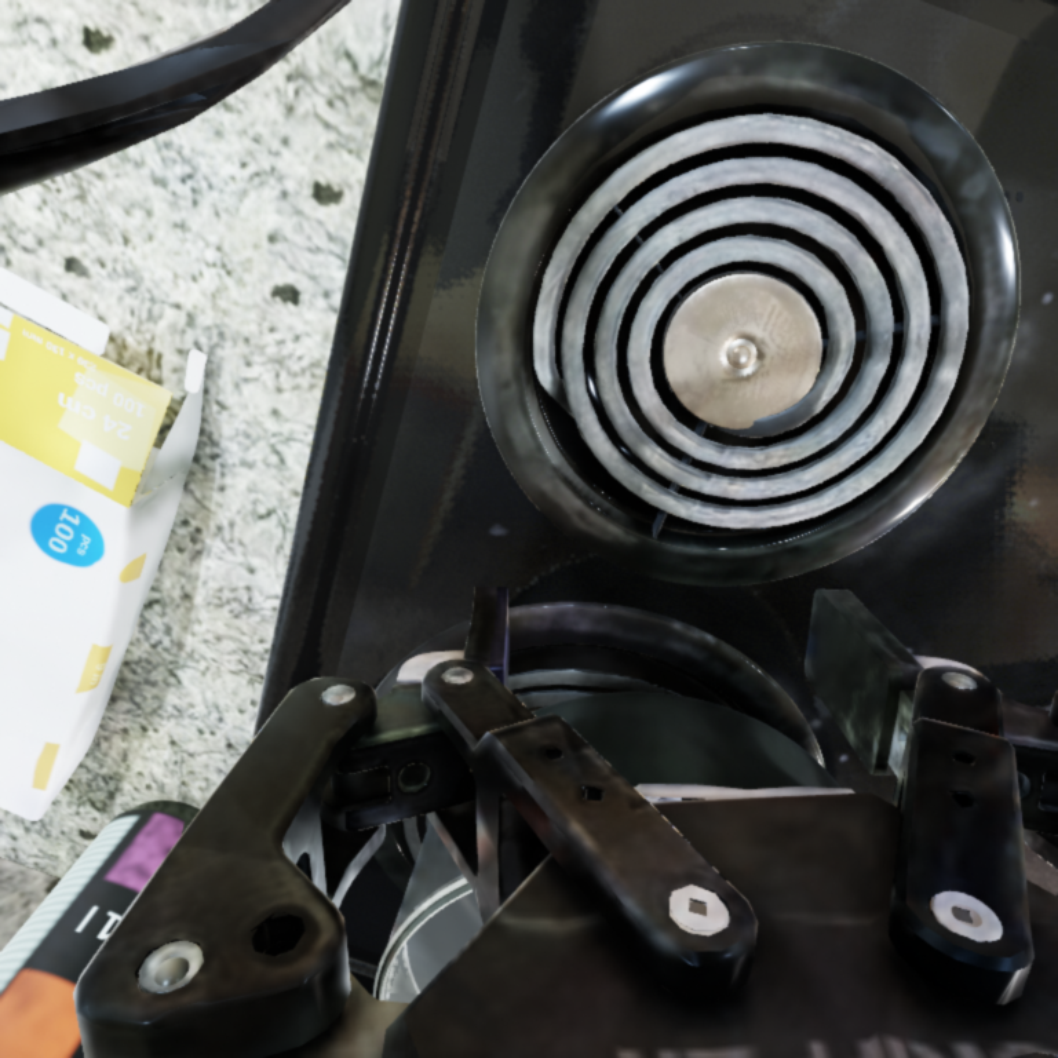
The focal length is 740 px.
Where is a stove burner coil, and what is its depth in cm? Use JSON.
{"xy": [741, 389], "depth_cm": 26.6}
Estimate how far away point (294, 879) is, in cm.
7.8
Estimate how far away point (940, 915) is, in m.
0.070
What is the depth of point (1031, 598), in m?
0.298
